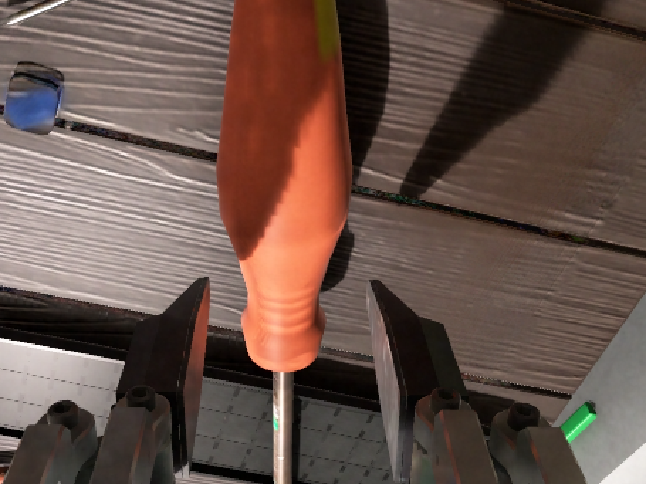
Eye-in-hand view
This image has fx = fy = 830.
Tell me if the spot at (547, 273) is farther away than the long orange handled screwdriver at (300, 180).
Yes

Tell me the distance from the viewpoint to the spot at (107, 303). No need to be exact. Don't use digits.
Nine inches

Give me the depth of the spot at (277, 210). No need to be exact. Don't use digits.
Seven inches

